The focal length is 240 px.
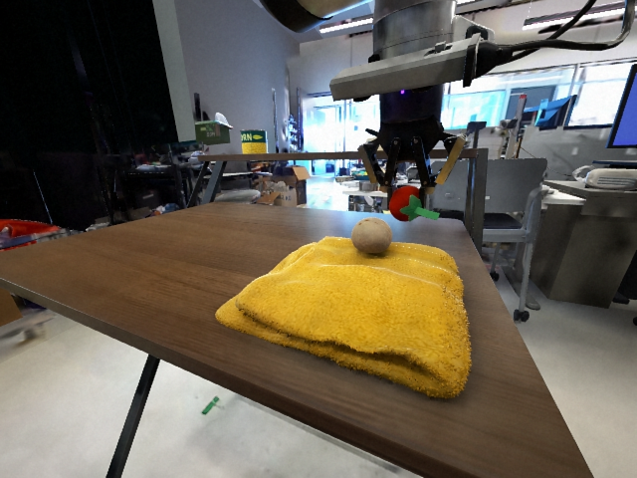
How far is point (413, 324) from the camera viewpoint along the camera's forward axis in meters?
0.157

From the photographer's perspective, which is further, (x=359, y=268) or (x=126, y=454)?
(x=126, y=454)

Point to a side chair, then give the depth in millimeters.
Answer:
(502, 184), 1102 millimeters

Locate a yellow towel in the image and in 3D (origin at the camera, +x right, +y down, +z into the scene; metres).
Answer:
[394, 320], at (0.052, 0.056, 0.164)

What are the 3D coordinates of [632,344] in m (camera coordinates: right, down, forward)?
(1.442, 0.482, 1.099)

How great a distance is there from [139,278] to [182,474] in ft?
2.463

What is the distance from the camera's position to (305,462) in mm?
687

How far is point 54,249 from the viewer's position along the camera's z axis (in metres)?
0.352

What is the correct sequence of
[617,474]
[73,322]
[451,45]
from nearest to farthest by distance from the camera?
1. [451,45]
2. [617,474]
3. [73,322]

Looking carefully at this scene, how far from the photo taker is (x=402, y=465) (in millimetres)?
112

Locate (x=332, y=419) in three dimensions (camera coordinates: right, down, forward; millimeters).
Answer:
(7, 92, 121)

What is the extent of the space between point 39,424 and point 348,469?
101.3cm

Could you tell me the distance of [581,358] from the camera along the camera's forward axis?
1027 mm

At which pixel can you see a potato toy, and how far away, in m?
[365, 232], 0.236 m

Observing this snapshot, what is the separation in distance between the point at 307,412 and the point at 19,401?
4.567ft

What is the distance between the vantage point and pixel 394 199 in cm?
35.6

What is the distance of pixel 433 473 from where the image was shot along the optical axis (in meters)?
0.106

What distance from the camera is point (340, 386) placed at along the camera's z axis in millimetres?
136

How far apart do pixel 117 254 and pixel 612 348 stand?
1828mm

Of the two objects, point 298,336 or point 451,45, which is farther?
point 451,45

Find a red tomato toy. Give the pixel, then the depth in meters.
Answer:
(404, 204), 0.346 meters
